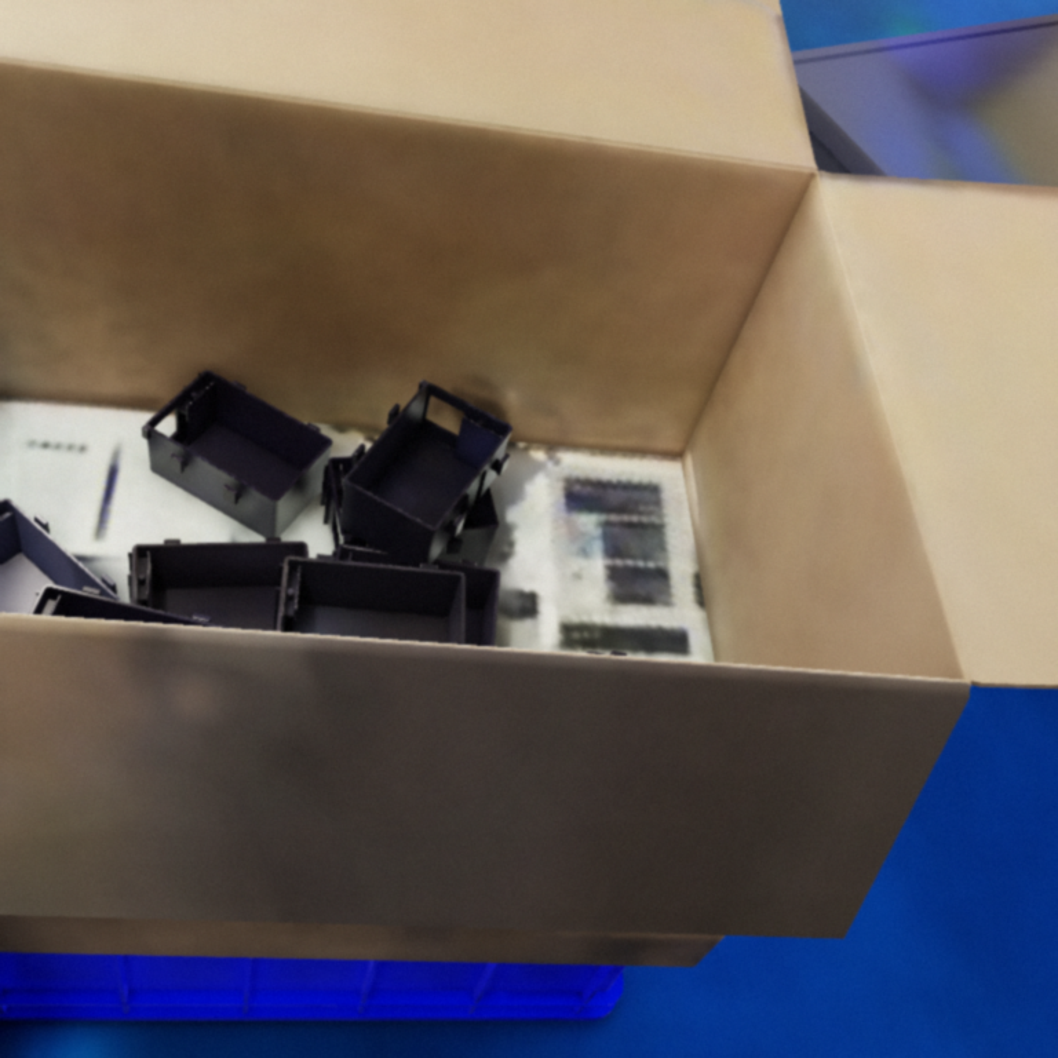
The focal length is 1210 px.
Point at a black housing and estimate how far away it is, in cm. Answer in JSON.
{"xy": [416, 460], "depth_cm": 96.7}
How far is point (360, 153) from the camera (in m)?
0.83
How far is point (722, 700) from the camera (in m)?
0.60
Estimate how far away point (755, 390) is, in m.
0.95
